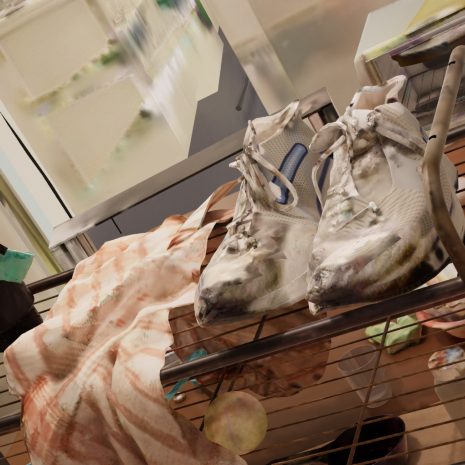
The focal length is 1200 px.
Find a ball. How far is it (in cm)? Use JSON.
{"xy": [230, 415], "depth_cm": 119.6}
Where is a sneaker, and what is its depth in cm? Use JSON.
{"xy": [400, 247], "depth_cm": 92.1}
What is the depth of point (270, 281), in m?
1.01
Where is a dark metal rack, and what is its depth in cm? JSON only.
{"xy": [437, 144], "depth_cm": 94.3}
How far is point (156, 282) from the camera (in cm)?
116.6
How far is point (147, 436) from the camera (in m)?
1.06
